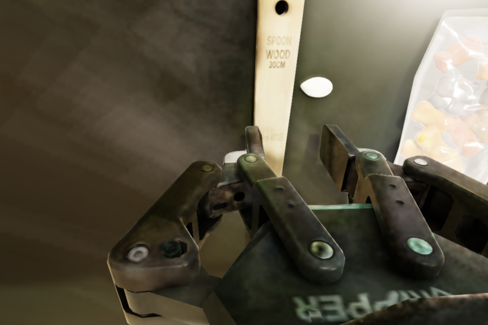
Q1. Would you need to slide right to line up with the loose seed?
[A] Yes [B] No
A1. A

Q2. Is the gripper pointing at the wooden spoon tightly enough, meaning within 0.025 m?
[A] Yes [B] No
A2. B

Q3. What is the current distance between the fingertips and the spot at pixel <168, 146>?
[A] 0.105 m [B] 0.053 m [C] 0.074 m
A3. C

